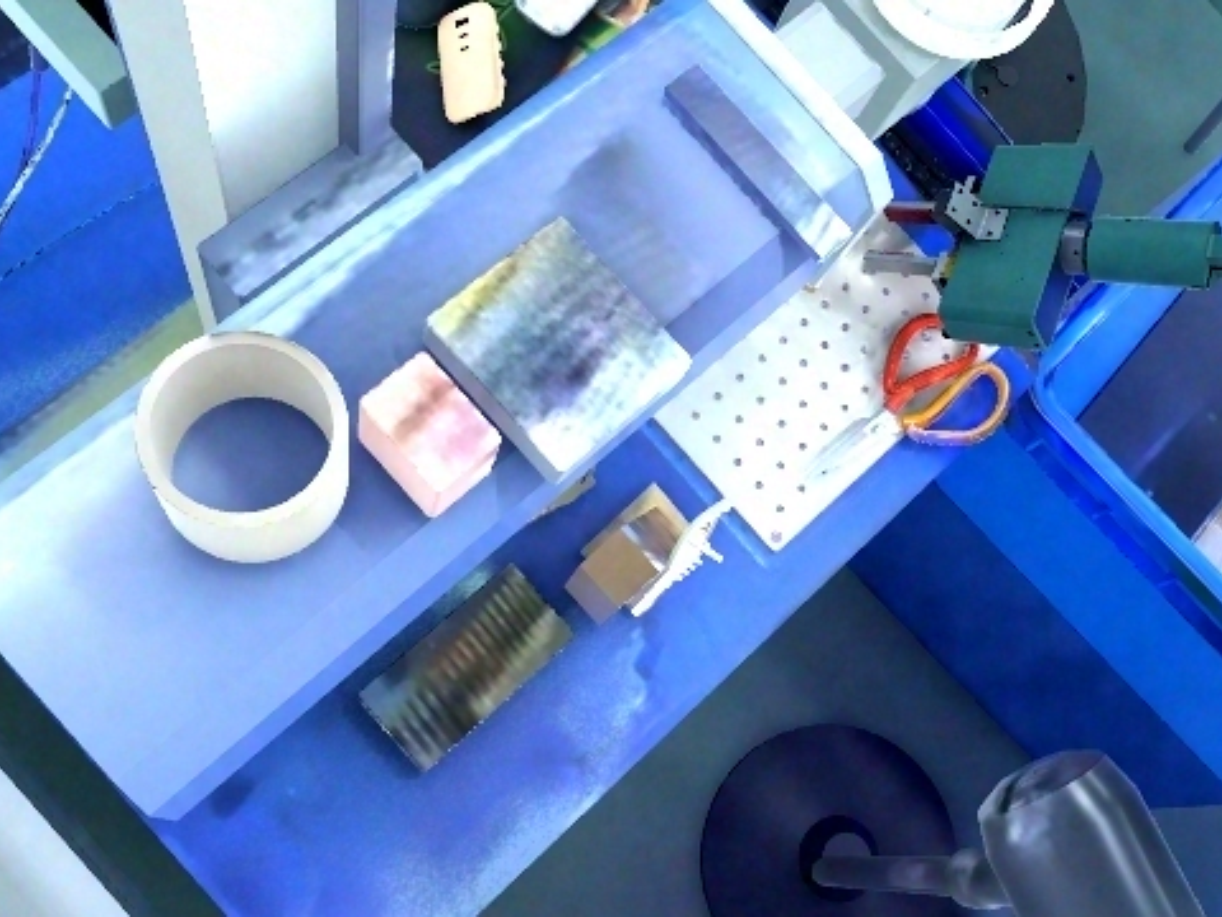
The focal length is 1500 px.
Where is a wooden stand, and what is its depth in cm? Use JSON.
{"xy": [630, 541], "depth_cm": 97.6}
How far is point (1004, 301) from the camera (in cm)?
104.6
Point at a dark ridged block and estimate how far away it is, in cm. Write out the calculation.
Pixel: (426, 727)
Edges: (389, 734), (541, 598)
Span in the image = √((541 − 389)² + (734 − 598)²) = 204 px
True span ≈ 13.9 cm
Depth = focal length × true span / span in the image = 1500 × 13.9 / 204 = 102.2 cm
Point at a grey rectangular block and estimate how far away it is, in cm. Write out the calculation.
Pixel: (561, 370)
Edges: (486, 271), (625, 427)
Span in the image = √((625 − 486)² + (427 − 271)²) = 209 px
True span ≈ 9.8 cm
Depth = focal length × true span / span in the image = 1500 × 9.8 / 209 = 70.3 cm
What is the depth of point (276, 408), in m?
0.698
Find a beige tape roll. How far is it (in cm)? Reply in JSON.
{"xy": [286, 380], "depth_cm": 66.3}
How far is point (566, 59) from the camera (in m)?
1.188
